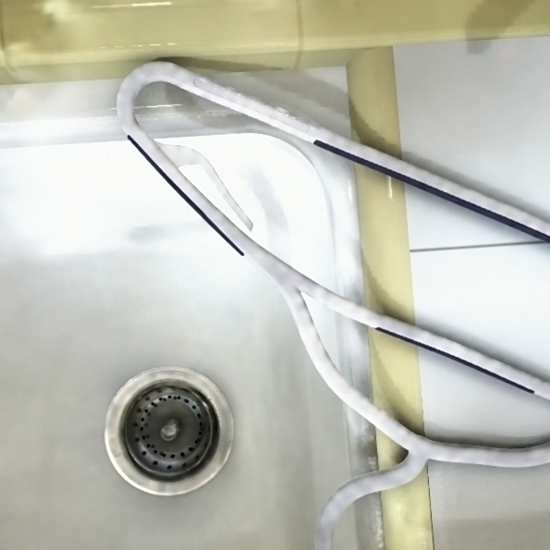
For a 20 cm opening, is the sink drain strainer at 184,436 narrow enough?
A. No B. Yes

B. Yes

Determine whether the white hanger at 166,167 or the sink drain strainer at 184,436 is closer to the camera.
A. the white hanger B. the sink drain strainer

A. the white hanger

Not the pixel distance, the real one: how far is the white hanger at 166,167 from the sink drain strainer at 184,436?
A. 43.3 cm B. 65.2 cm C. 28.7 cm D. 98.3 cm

C. 28.7 cm

